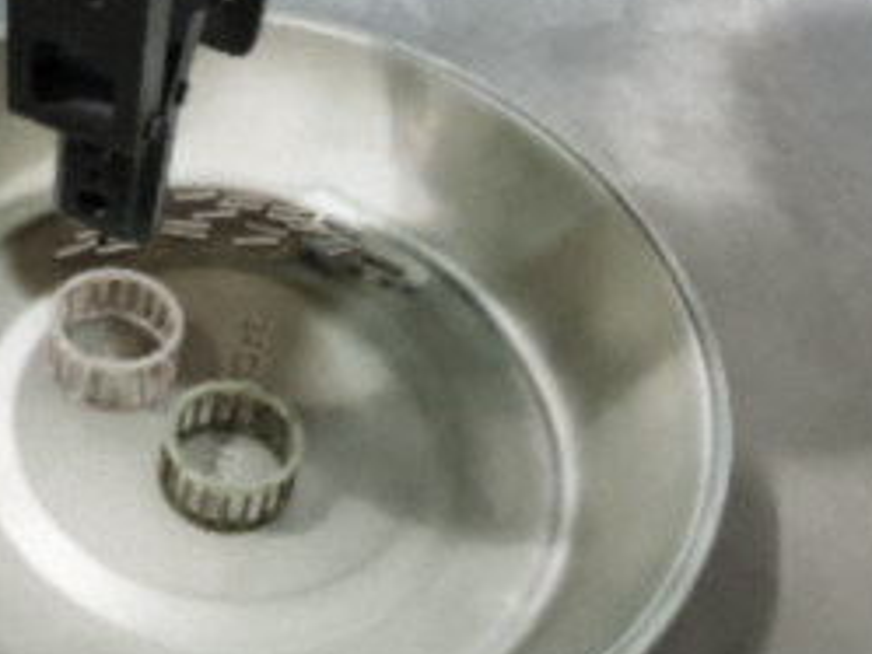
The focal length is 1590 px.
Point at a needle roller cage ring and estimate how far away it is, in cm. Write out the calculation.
Pixel: (64, 344)
Edge pixels: (113, 269), (113, 412)
Apparent size = 412 - 269 = 143 px
Real size: about 3.7 cm
Distance = focal length * real size / apparent size = 1590 * 3.7 / 143 = 41.1 cm
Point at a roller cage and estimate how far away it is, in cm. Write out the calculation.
Pixel: (229, 487)
Edge pixels: (207, 531), (249, 385)
Apparent size = sqrt((249 - 207)^2 + (531 - 385)^2) = 152 px
Real size: about 3.7 cm
Distance = focal length * real size / apparent size = 1590 * 3.7 / 152 = 38.7 cm
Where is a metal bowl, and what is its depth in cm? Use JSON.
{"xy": [306, 645], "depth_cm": 36.8}
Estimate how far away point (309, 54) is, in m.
0.452
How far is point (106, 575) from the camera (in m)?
0.367
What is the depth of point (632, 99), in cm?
53.1
